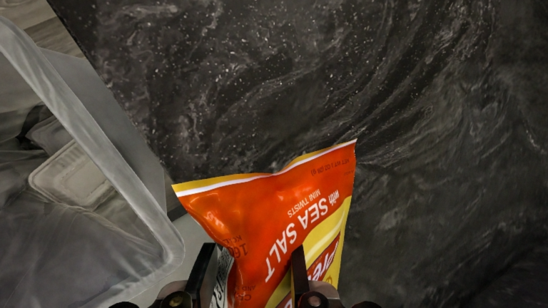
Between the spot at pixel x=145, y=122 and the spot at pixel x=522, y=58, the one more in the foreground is the spot at pixel x=145, y=122.
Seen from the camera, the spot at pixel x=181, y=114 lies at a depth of 19.2 cm.
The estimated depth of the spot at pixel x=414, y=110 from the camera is 26.5 cm.
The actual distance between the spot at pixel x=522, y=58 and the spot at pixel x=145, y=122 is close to 38.4 cm.
